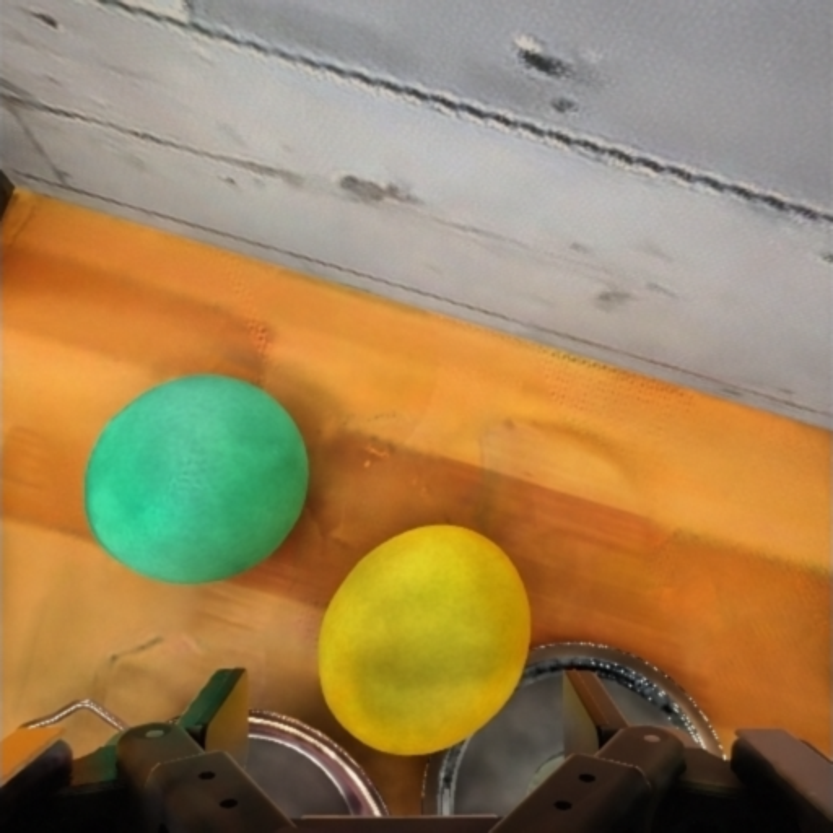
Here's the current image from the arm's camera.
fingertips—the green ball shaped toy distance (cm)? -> 7.7 cm
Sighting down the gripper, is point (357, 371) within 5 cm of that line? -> no
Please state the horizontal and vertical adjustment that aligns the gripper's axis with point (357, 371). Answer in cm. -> 1.8 cm to the left, then 8.6 cm up
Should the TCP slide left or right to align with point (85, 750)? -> left
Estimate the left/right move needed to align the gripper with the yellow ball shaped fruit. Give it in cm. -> 0.6 cm to the right
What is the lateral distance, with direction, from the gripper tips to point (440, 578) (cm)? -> 0.9 cm to the right
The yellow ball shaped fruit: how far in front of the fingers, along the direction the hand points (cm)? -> 1.2 cm
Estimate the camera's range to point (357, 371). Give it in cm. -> 27.8 cm
